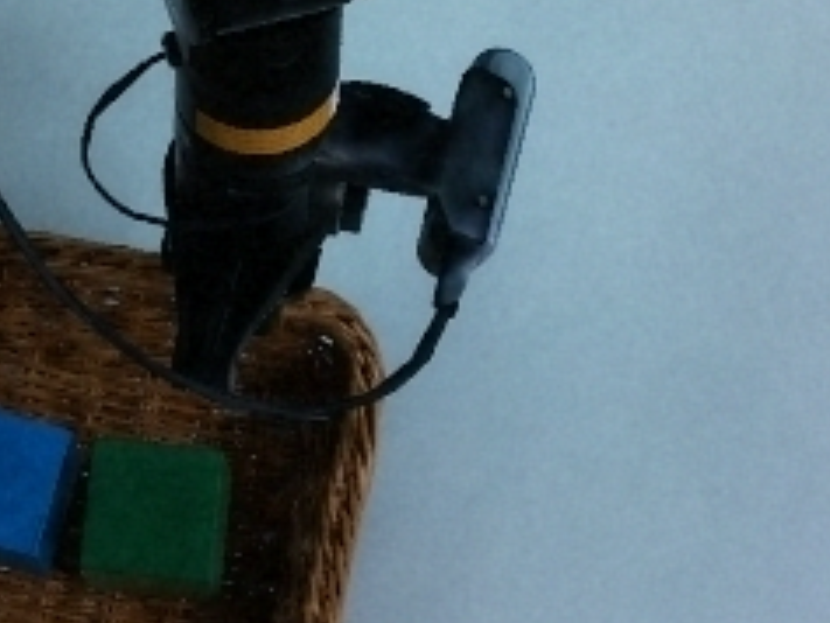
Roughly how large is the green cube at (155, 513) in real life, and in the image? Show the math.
True size ≈ 5.8 cm
Endpoints: (147, 594), (162, 444)
Apparent size = √((162 - 147)² + (594 - 444)²) = 151 px
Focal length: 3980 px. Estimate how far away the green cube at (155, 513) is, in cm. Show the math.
Distance from the camera = focal length × true size / apparent size = 3980 × 5.8 / 151 = 152.9 cm
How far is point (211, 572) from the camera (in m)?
1.455
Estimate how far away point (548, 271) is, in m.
1.554
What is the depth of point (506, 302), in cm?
155.1
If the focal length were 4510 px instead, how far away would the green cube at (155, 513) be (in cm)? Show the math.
Distance from the camera = focal length × true size / apparent size = 4510 × 5.8 / 151 = 173.2 cm
